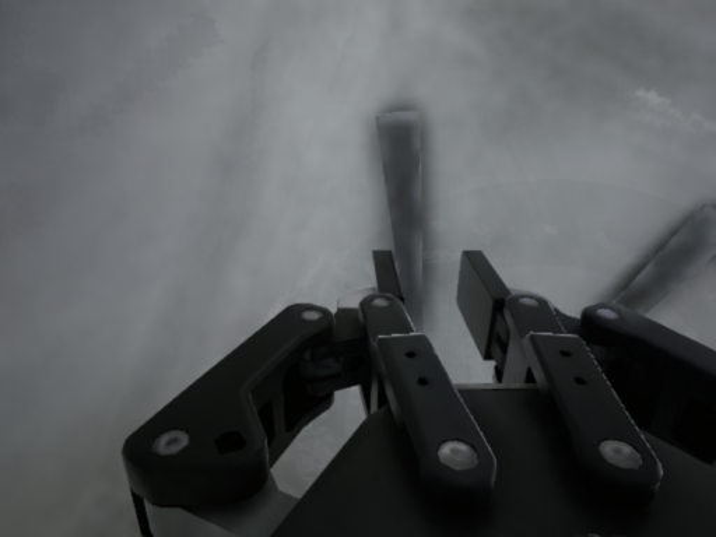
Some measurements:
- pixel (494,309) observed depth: 137 mm
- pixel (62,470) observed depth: 183 mm
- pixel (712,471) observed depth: 81 mm
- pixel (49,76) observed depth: 94 mm
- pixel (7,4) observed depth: 80 mm
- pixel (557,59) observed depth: 189 mm
